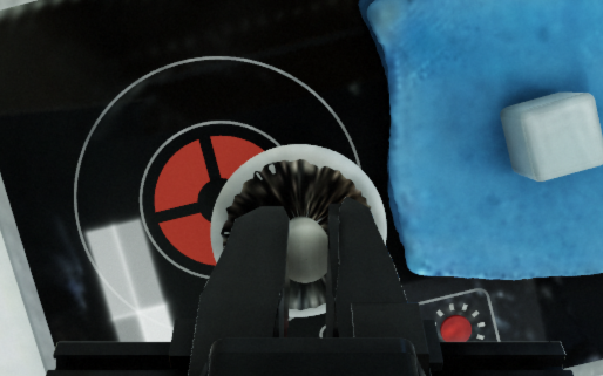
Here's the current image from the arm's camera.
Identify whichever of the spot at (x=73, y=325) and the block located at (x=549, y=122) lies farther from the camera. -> The spot at (x=73, y=325).
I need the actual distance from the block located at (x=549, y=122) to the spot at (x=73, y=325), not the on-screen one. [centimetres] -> 18.7 centimeters.
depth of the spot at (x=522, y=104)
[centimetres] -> 22.8 centimeters.
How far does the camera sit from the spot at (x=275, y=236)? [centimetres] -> 14.6 centimeters.
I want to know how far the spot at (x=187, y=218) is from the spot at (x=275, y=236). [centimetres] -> 10.9 centimeters.
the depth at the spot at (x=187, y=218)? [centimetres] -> 24.8 centimeters.
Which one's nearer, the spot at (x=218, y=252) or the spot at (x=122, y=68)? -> The spot at (x=218, y=252).
